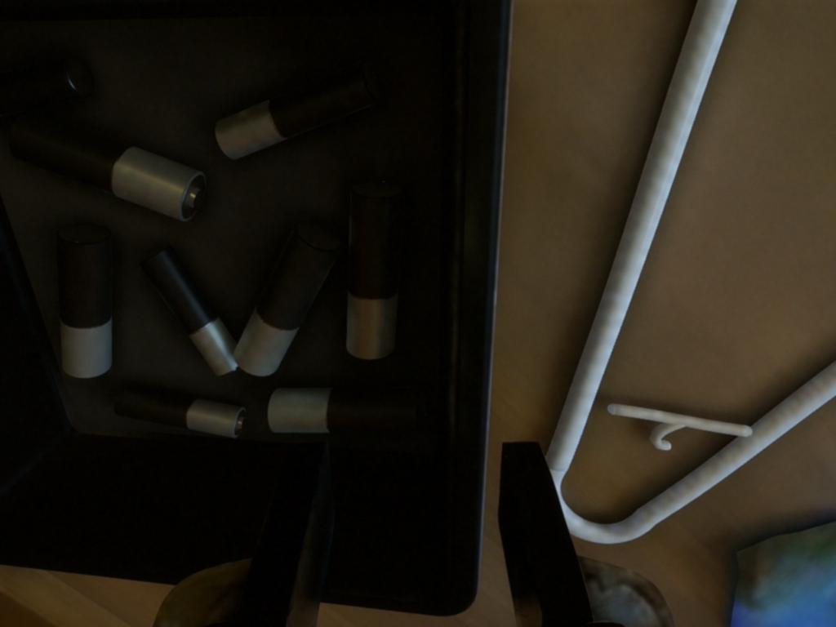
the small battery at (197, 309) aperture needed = 0.4 inches.
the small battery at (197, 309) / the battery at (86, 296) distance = 1.3 inches.
